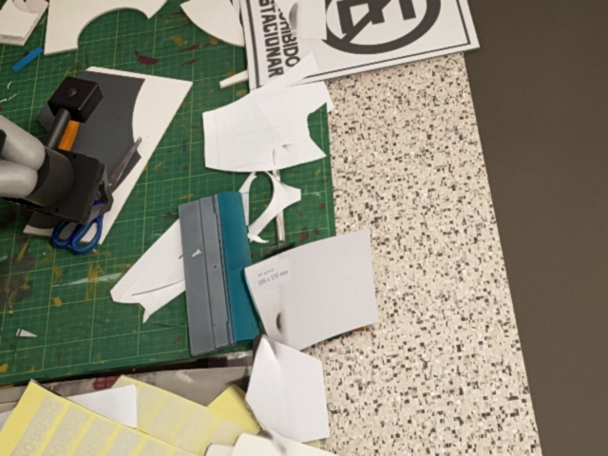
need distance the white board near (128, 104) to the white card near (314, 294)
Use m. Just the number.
0.4
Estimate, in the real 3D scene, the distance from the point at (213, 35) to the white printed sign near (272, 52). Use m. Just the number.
0.1
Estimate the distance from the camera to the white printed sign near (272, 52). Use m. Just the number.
1.4
